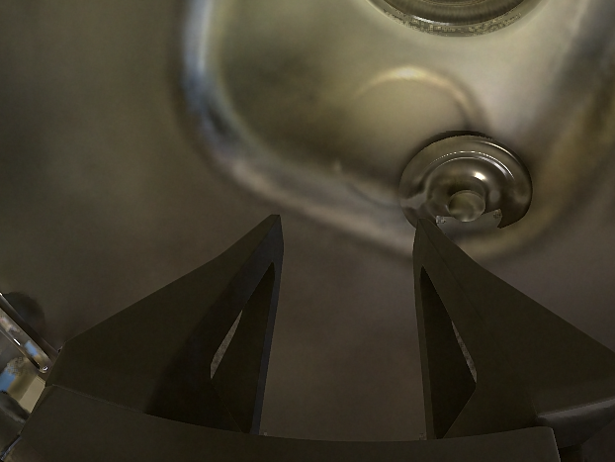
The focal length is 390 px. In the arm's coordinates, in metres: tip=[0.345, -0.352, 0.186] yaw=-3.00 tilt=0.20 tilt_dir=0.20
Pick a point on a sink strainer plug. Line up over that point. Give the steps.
Sink strainer plug: at (454, 183)
Going straight down, the gripper lands at: (396, 89)
Gap right in the image: about 0.042 m
Gap up in the image: about -0.053 m
Image right, in the arm's axes = (cos(yaw), sin(yaw)) = (cos(-3.00), sin(-3.00)) = (-0.990, -0.141)
Image up, in the arm's axes = (-sin(yaw), cos(yaw)) = (0.141, -0.990)
Move = gap right * image right + gap up * image up = 0.042 * (-0.990, -0.141) + (-0.053) * (0.141, -0.990) = (-0.049, 0.047) m
New position = tip + move = (0.345, -0.352) + (-0.049, 0.047) = (0.296, -0.305) m
Distance to move = sqrt((-0.049)^2 + 0.047^2) = 0.068 m
Lined up already (within 0.02 m)? 0.068 >= 0.02, so no
